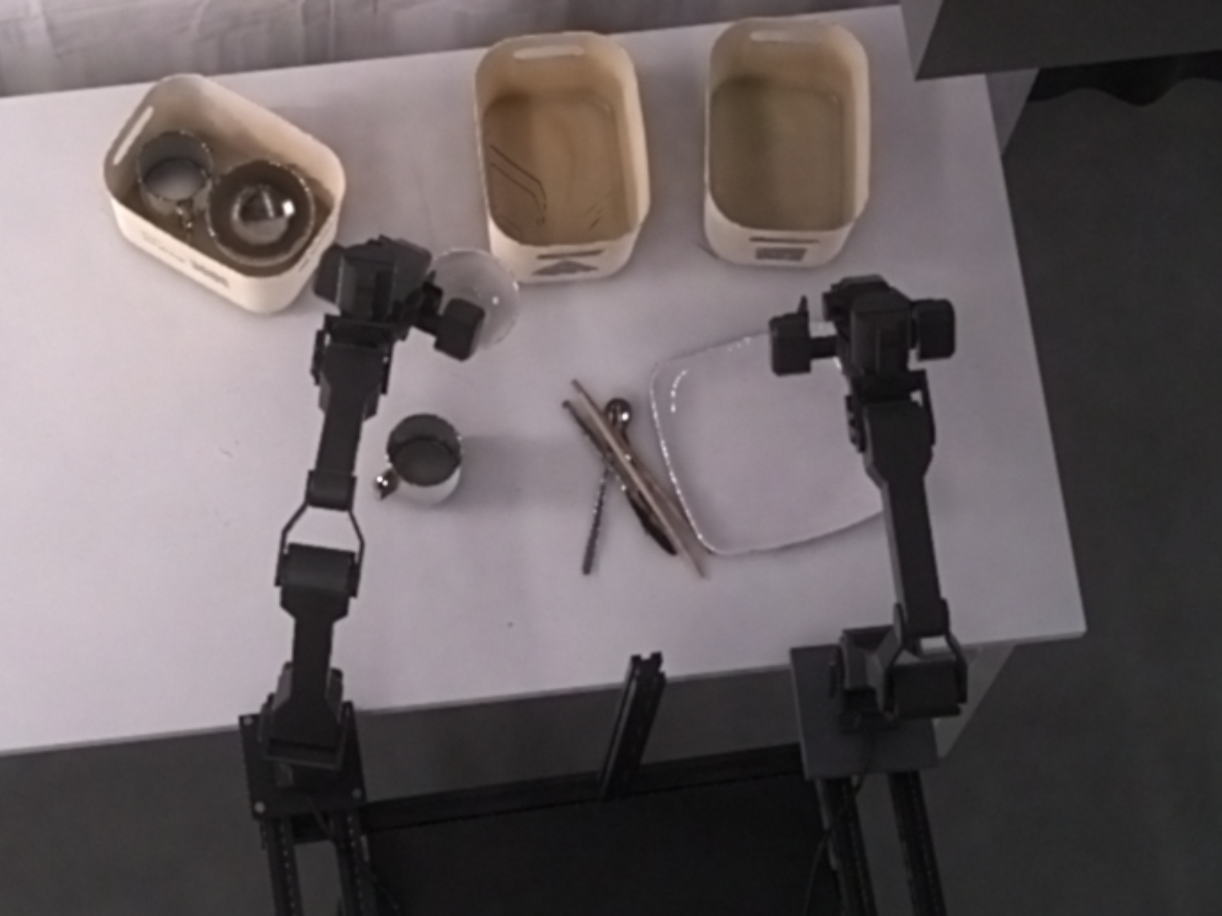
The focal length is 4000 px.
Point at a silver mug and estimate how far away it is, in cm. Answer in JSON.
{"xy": [185, 160], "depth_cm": 450.4}
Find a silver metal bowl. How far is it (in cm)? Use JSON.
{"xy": [264, 194], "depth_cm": 447.2}
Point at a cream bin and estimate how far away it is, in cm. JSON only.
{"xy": [552, 169], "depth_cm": 450.2}
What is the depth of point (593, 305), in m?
4.448
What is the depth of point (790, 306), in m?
4.446
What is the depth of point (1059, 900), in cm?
496.1
